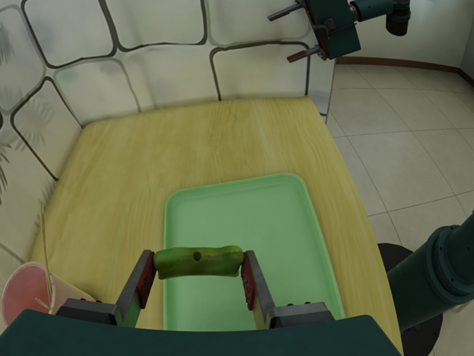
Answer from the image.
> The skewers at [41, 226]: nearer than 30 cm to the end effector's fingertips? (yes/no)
yes
